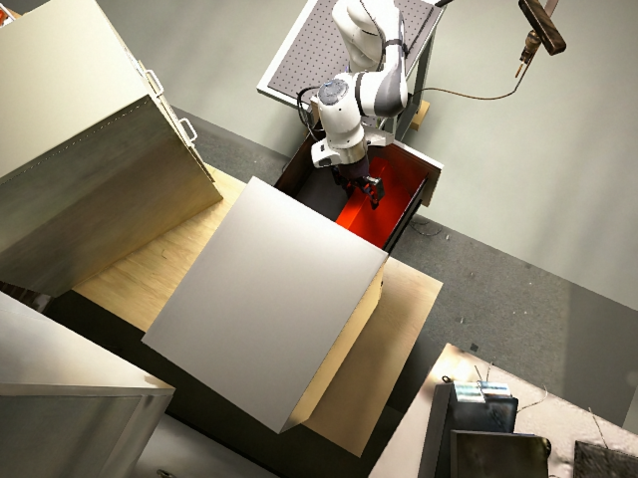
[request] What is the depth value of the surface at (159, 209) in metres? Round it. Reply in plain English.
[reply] The z-distance from the camera to the surface at (159, 209) is 1.9m.
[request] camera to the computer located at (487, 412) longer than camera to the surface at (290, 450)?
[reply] no
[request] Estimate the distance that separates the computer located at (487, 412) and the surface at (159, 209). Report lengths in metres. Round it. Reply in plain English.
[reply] A string stretched from the computer located at (487, 412) to the surface at (159, 209) would measure 1.2m.
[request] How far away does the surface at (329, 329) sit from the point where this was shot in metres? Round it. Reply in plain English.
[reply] The distance from the camera to the surface at (329, 329) is 1.3m.
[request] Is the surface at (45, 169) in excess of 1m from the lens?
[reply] yes
